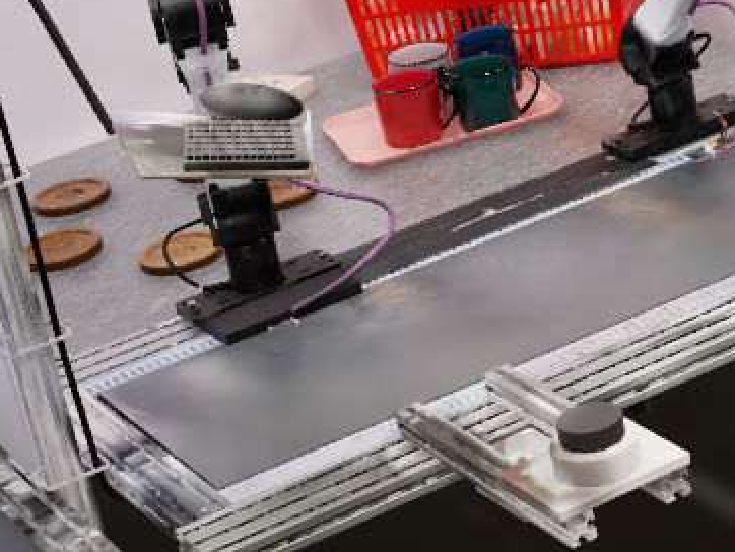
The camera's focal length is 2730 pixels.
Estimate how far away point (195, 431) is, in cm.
297.7
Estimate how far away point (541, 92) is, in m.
3.800
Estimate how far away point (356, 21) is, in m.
3.901
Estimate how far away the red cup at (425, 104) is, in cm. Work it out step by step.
Physical size: about 11.6 cm
Edge pixels: (377, 116), (458, 96)
Size in pixels = sqrt((458 - 377)^2 + (116 - 96)^2) = 83 px
Distance = focal length * physical size / size in pixels = 2730 * 11.6 / 83 = 381.5 cm
